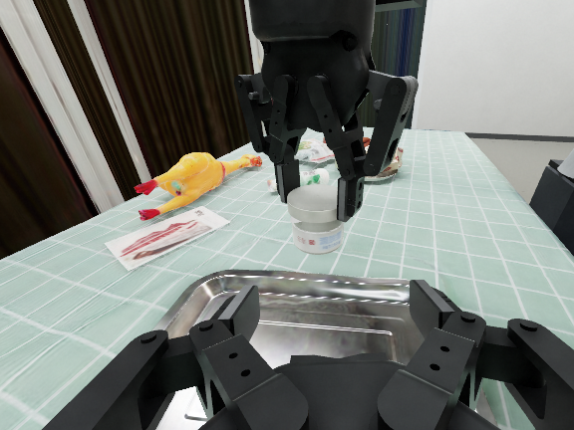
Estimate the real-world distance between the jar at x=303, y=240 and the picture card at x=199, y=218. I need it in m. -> 0.262
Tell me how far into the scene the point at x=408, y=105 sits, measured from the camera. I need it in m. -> 0.138
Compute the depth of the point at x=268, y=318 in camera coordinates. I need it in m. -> 0.243
